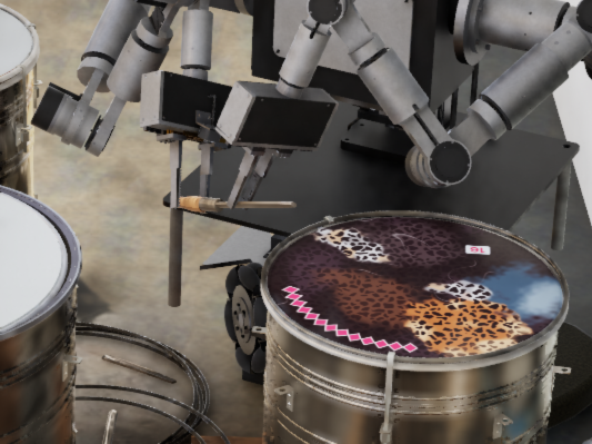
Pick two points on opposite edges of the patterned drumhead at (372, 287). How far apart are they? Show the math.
True size ≈ 41.5 cm
Edge pixels: (261, 279), (568, 301)
Apparent size = √((568 − 261)² + (301 − 279)²) = 308 px
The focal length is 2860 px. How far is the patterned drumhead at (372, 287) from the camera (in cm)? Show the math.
Distance from the camera = focal length × true size ÷ apparent size = 2860 × 41.5 ÷ 308 = 385.4 cm
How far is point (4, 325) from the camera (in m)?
3.669
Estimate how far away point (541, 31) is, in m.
4.081
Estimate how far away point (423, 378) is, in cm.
371.0
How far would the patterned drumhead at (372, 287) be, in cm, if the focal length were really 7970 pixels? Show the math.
Distance from the camera = focal length × true size ÷ apparent size = 7970 × 41.5 ÷ 308 = 1073.9 cm
